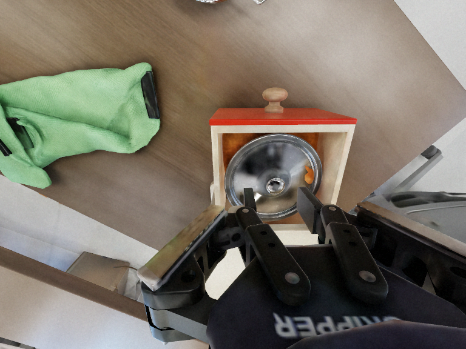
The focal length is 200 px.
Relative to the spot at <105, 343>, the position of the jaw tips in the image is higher.
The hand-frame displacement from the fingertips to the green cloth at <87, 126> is 21.2 cm to the left, 5.0 cm up and 8.9 cm forward.
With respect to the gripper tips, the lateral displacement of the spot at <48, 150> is 26.5 cm to the left.
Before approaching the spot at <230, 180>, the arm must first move 3.8 cm to the left and 0.3 cm up.
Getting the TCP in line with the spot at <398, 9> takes 12.8 cm to the right and 16.4 cm up.
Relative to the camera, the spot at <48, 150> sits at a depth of 24.6 cm.
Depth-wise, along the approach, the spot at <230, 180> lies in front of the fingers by 2.9 cm.
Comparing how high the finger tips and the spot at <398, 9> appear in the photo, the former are lower.
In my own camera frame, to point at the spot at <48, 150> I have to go up.
